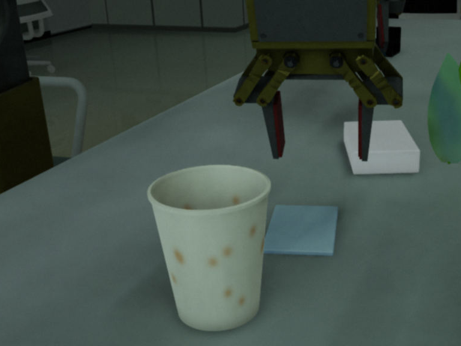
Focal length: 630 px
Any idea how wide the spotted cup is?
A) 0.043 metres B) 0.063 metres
B
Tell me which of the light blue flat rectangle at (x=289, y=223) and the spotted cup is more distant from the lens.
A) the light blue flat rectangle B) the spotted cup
A
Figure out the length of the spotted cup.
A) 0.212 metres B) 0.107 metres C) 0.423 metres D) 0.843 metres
B
